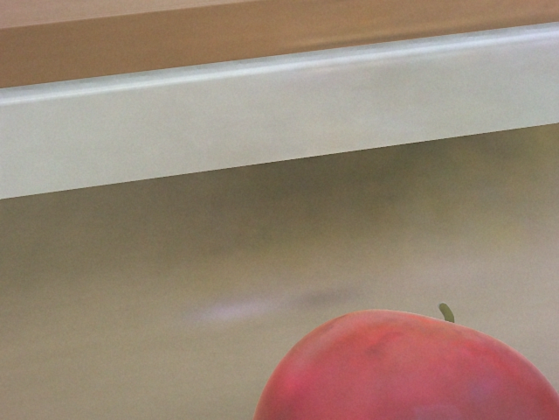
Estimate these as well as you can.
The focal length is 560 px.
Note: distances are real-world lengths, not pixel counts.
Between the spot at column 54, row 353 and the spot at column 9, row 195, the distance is 117 mm.
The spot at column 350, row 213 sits 399 mm from the camera.
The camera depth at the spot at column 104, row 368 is 338 mm.
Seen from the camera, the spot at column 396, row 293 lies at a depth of 364 mm.
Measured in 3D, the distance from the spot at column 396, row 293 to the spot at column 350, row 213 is 67 mm.
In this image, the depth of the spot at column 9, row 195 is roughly 276 mm.
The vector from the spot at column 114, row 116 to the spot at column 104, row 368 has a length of 168 mm.
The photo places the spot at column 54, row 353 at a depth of 344 mm.
